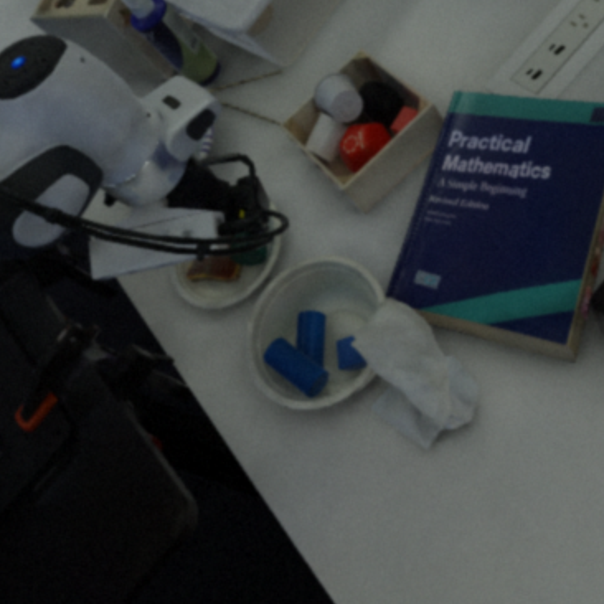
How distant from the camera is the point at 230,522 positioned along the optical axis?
171.1 cm

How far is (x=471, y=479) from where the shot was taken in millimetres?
756

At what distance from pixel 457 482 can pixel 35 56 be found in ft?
1.67

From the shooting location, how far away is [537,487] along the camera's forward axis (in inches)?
28.66

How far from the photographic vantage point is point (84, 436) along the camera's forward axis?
2.574ft

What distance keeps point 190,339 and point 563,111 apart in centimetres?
47.4

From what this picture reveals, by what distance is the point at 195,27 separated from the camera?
1.14 meters

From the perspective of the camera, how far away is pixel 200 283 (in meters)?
0.97

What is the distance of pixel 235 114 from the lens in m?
1.04

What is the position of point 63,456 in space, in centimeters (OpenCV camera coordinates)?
(-21.4, 13.5, 78.8)

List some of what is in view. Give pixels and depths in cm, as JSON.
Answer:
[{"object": "spray bottle", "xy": [162, 18], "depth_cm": 97.2}, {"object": "blue book", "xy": [497, 165], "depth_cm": 79.3}, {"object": "plate", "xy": [205, 296], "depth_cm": 95.1}]

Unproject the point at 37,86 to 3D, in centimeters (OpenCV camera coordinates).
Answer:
(-20.0, -16.3, 61.4)

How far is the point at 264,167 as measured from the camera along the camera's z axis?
990 millimetres
